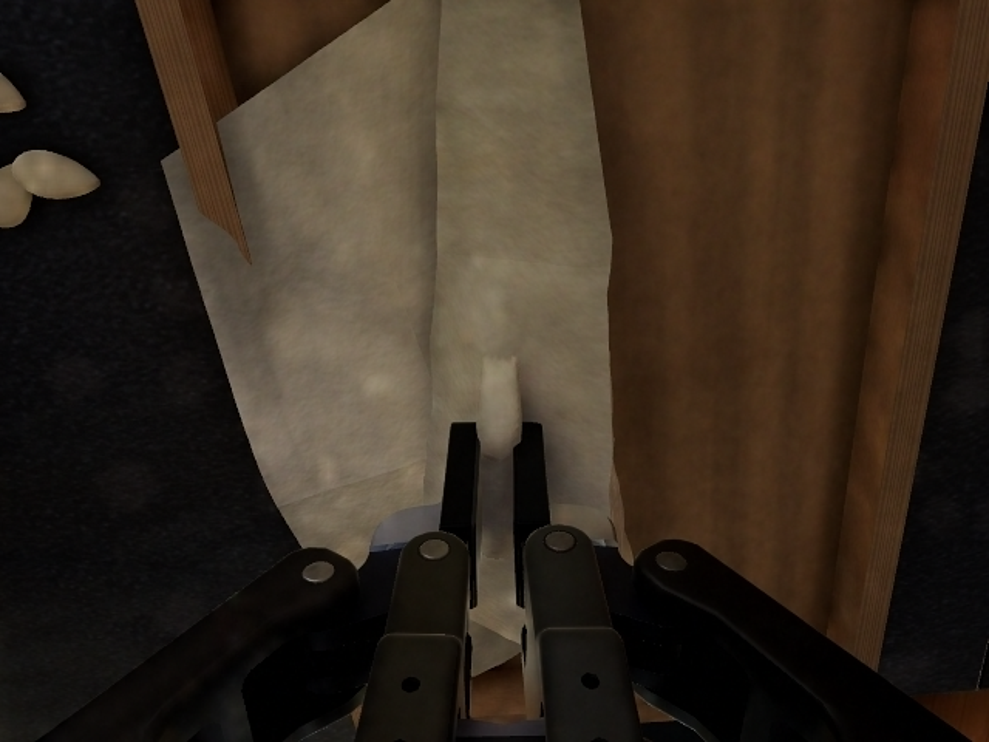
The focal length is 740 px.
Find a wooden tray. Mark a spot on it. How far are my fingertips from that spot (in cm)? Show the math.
Where the fingertips would meet: at (497, 461), depth: about 16.9 cm
Wooden tray: at (940, 107), depth: about 14.6 cm
Forward = object depth - fingertip depth = 14.6 - 16.9 = -2.3 cm
Right of the fingertips: about 8.8 cm
Down from the fingertips: about -7.3 cm
Total distance = sqrt(forward^2 + right^2 + down^2) = sqrt((-2.3)^2 + 8.8^2 + (-7.3)^2) = 11.7 cm
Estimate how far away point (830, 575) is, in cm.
22.5
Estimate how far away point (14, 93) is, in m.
0.166
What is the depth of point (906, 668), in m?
0.256
